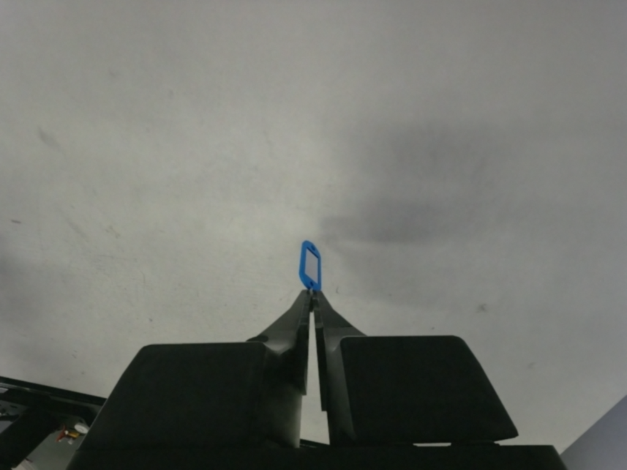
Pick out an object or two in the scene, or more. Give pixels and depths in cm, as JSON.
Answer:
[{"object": "blue keyring accessory", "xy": [308, 251], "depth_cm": 16.6}]

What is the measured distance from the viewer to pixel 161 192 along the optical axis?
19.9 centimetres

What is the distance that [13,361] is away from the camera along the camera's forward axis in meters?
0.366

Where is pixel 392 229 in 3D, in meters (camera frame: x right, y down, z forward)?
(0.071, -0.005, 0.184)

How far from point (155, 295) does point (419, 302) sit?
31.2 centimetres

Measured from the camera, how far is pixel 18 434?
0.354 m

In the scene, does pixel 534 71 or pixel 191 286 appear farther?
pixel 191 286

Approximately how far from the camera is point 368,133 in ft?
0.515

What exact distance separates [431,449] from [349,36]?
0.195 m

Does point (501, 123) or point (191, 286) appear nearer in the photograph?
point (501, 123)

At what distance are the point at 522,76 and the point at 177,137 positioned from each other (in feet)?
0.853

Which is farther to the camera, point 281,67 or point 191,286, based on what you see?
point 191,286

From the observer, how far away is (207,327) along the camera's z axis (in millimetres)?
265

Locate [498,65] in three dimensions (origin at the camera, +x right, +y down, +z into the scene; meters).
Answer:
(0.121, -0.111, 0.133)

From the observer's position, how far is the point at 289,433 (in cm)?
6.2

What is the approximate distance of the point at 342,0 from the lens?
130mm

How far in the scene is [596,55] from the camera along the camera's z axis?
125 millimetres
